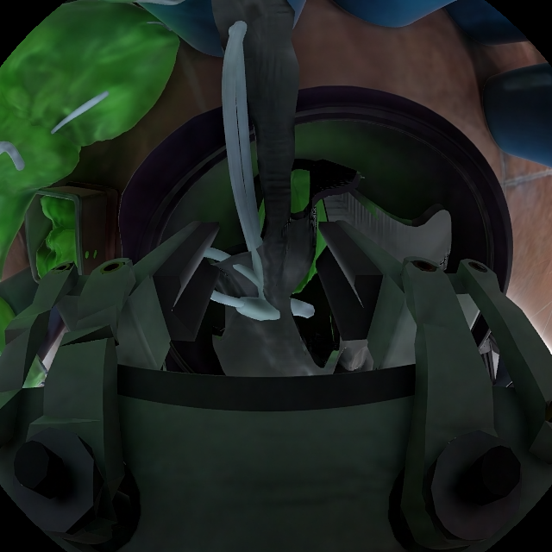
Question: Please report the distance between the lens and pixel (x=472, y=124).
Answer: 30.0 cm

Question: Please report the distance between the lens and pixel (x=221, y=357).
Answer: 12.2 cm

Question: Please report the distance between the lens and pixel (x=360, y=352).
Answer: 11.0 cm

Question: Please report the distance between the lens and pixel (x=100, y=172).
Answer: 34.0 cm

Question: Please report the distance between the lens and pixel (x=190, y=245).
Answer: 7.2 cm

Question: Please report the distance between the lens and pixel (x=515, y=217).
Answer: 39.0 cm

